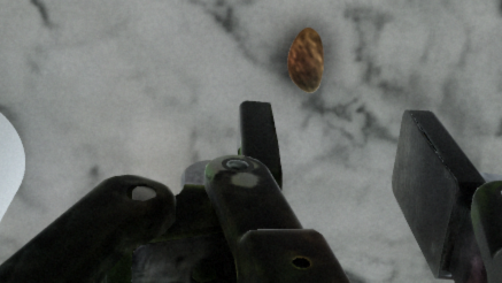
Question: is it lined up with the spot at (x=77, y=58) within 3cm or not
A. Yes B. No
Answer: B

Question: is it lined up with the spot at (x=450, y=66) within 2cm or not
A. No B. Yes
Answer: A

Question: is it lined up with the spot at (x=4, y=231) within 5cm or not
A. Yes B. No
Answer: B

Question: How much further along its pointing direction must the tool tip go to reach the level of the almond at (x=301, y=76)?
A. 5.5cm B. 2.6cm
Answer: A

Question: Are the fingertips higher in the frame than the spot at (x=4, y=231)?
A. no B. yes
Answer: B

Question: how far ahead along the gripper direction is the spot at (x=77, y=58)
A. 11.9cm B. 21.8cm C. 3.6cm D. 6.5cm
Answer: D

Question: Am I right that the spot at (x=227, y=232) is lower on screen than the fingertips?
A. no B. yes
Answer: B

